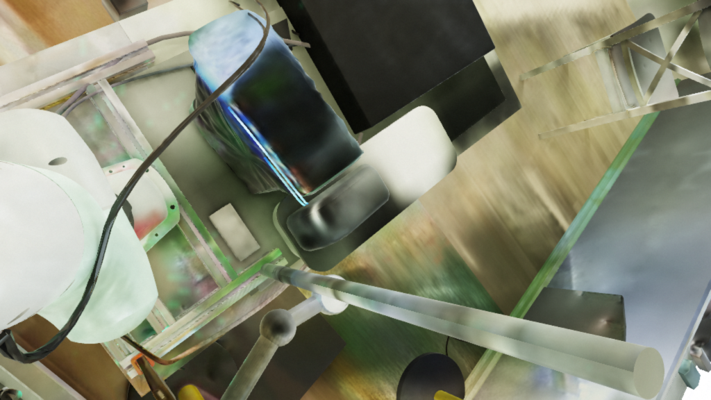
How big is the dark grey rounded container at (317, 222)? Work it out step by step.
True size ≈ 19.4 cm
Opposite edges: (296, 241), (382, 179)
Size in pixels = √((382 - 296)² + (241 - 179)²) = 106 px
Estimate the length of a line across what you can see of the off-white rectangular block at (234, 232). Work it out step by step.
True size ≈ 11.0 cm
Opposite edges: (219, 209), (249, 255)
Size in pixels = √((249 - 219)² + (255 - 209)²) = 55 px
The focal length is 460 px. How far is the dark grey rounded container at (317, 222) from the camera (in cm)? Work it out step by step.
Distance = focal length · true size / size in pixels = 460 · 19.4 / 106 = 84.2 cm
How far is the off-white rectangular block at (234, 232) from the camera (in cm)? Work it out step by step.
Distance = focal length · true size / size in pixels = 460 · 11.0 / 55 = 92.0 cm
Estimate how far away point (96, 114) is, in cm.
83.9
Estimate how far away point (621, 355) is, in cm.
25.0
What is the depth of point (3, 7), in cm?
138.9
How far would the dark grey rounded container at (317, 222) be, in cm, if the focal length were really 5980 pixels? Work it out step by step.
Distance = focal length · true size / size in pixels = 5980 · 19.4 / 106 = 1094.5 cm
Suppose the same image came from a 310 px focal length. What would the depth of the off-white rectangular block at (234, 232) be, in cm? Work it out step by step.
Distance = focal length · true size / size in pixels = 310 · 11.0 / 55 = 62.0 cm
